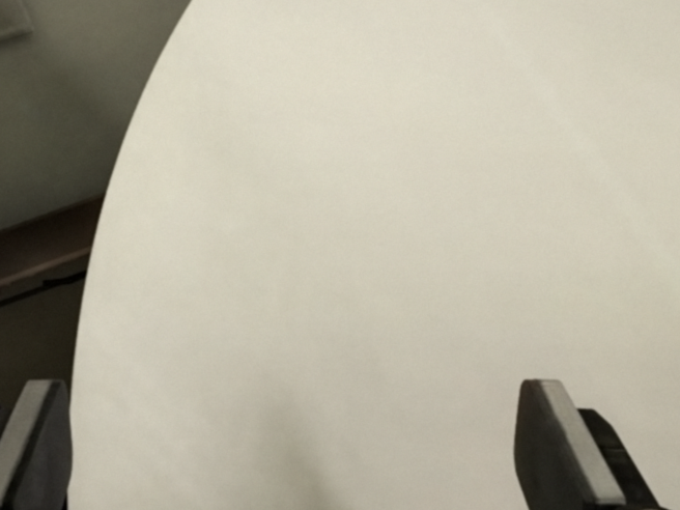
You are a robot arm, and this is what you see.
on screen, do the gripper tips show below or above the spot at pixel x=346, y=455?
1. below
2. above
2. above

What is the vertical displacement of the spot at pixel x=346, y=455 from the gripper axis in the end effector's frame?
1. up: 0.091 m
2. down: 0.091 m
2. down: 0.091 m

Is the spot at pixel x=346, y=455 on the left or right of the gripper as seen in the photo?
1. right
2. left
1. right

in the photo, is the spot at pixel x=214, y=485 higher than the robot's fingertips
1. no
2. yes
1. no

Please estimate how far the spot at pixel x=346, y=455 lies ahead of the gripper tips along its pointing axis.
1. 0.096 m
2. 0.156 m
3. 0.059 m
1. 0.096 m

